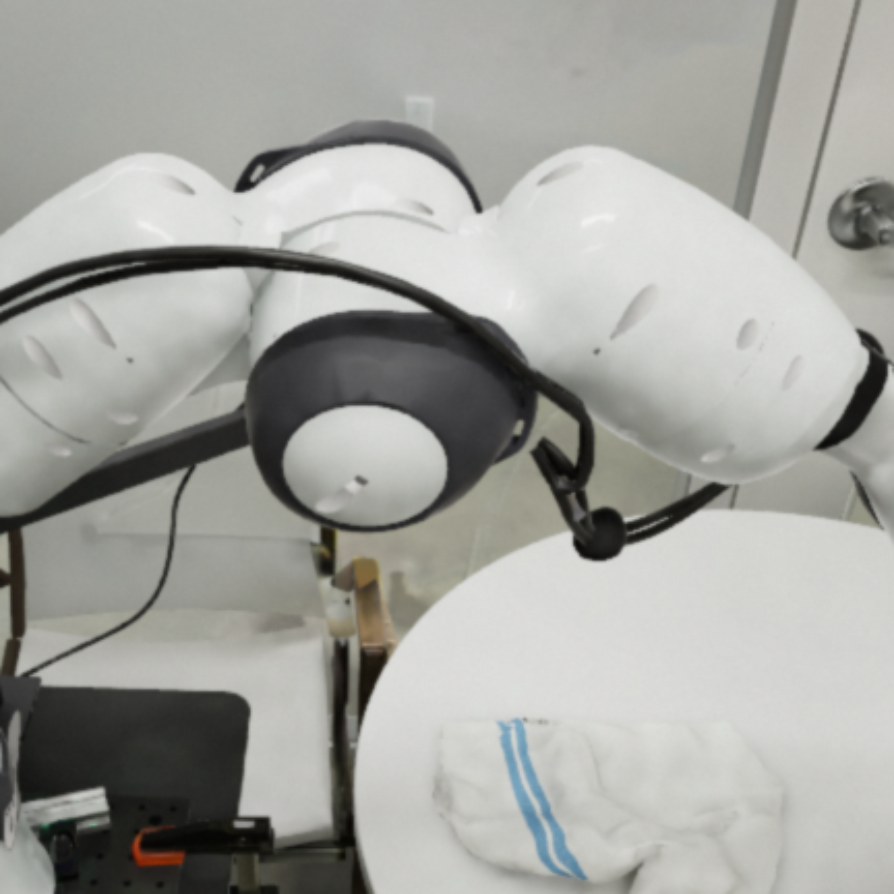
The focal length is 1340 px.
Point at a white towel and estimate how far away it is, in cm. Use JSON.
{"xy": [673, 824], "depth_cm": 122.5}
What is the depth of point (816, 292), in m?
0.60
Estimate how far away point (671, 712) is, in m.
1.34
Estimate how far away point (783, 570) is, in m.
1.52
